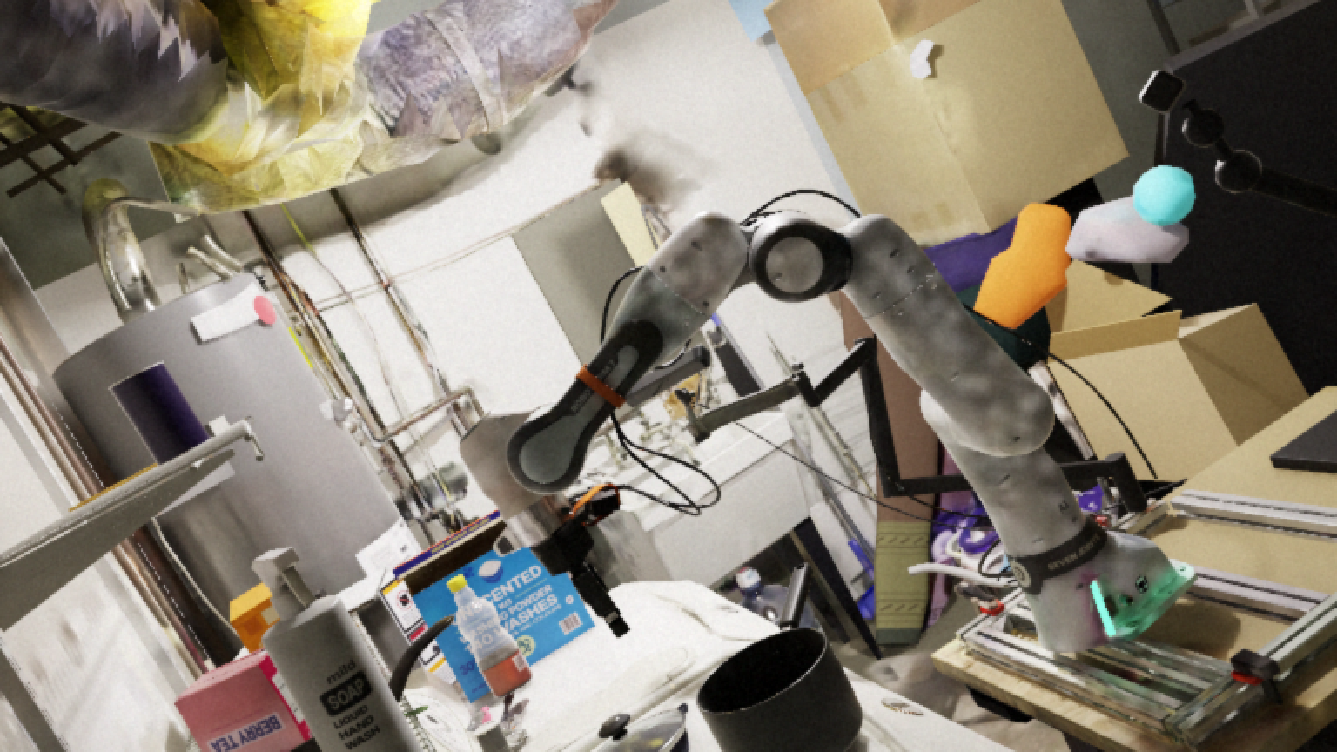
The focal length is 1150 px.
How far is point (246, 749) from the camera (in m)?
1.401
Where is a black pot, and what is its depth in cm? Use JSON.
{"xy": [799, 671], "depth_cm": 155.9}
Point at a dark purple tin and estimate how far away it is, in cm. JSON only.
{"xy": [166, 436], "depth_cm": 166.9}
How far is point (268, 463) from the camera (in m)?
2.421
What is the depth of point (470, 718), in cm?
218.7
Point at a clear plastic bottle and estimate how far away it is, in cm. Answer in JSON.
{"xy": [472, 625], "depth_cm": 217.1}
